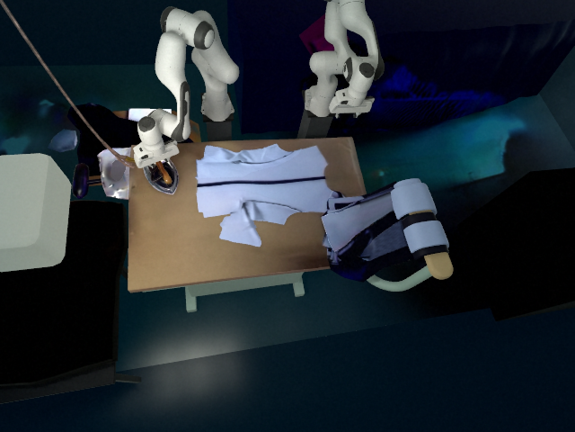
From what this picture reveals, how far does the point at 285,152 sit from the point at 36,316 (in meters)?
1.388

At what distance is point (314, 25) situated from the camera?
248.7 cm

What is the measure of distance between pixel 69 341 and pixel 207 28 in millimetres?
1377

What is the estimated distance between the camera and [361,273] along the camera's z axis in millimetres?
1708

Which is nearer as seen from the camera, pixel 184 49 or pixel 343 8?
pixel 184 49

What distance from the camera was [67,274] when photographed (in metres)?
1.582

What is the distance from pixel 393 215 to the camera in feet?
5.216

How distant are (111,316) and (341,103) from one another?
1384 mm

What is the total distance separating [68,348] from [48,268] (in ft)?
1.222

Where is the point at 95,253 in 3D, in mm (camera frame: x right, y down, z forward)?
(-887, 172, 1637)

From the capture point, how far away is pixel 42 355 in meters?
1.449

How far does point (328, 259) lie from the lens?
172.9 centimetres

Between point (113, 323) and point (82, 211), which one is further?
point (82, 211)

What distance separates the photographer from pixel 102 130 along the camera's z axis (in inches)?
83.21

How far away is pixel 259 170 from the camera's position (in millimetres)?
1898

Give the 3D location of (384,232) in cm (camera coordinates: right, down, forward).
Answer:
(44.3, 7.6, 161.1)

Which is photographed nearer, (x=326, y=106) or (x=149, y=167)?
(x=149, y=167)
